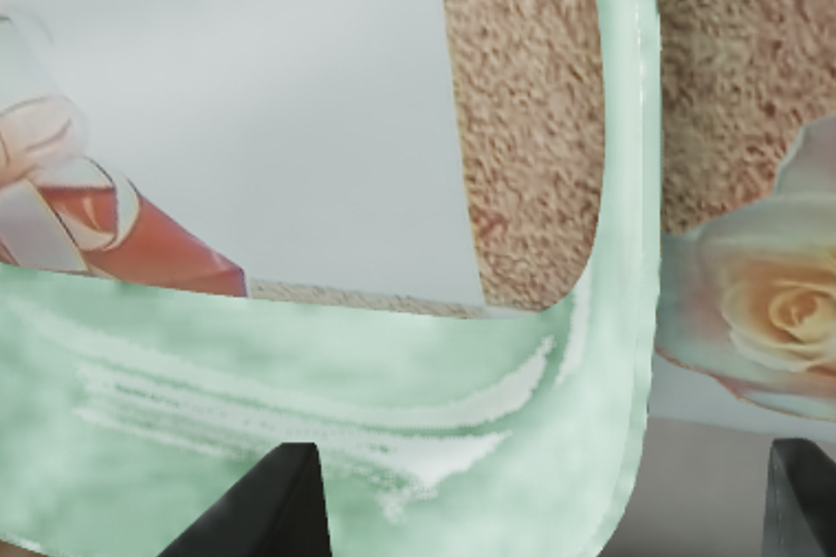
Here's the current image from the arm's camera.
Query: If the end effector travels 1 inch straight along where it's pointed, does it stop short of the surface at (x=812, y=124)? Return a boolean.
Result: True
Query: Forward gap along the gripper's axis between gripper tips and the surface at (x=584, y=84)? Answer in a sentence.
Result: For the fingertips to be even with the surface at (x=584, y=84), the arm must advance 2.9 inches.
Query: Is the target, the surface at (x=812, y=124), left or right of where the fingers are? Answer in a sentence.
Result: Relative to the gripper, the surface at (x=812, y=124) is on the right.
